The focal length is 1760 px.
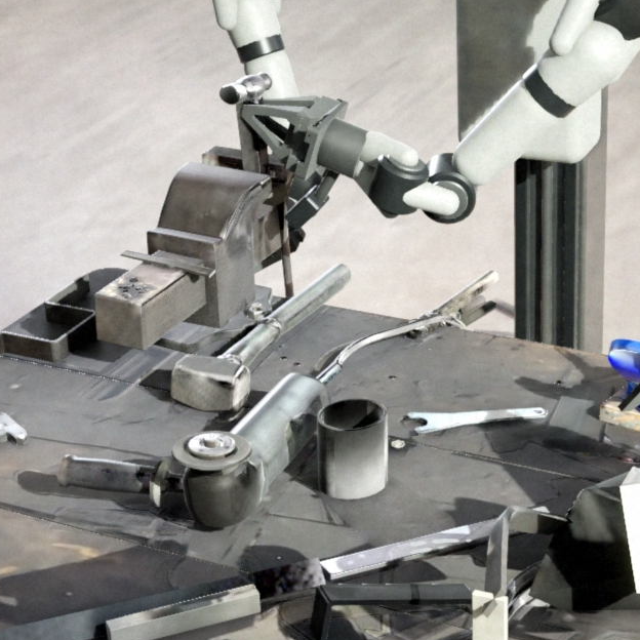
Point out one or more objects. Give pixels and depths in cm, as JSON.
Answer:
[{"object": "pale grey rectangular block", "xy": [192, 615], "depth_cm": 146.0}, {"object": "small silver hammer", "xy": [258, 158], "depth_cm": 199.0}, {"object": "silver caliper", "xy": [10, 428], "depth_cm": 178.2}, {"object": "bent black bracket", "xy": [415, 596], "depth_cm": 144.8}]

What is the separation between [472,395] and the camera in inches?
71.48

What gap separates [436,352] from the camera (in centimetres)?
190.8

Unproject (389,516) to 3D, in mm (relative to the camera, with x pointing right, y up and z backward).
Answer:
(64, -180, -1613)

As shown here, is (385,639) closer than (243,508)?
Yes

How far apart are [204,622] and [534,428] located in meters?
0.443

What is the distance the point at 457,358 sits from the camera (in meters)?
1.893

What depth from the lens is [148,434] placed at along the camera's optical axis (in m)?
1.773

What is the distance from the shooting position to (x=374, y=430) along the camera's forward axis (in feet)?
5.299

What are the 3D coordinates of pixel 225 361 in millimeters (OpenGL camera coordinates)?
(-98, -43, -1818)

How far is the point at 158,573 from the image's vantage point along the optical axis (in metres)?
1.546

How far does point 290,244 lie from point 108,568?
76.1 centimetres

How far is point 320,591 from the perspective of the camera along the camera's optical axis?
143.8 cm

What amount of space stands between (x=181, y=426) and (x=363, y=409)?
8.78 inches

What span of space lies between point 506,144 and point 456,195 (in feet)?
0.263

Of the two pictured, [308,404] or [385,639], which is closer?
[385,639]

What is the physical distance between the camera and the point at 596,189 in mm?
2363

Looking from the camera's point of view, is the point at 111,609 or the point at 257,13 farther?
the point at 257,13
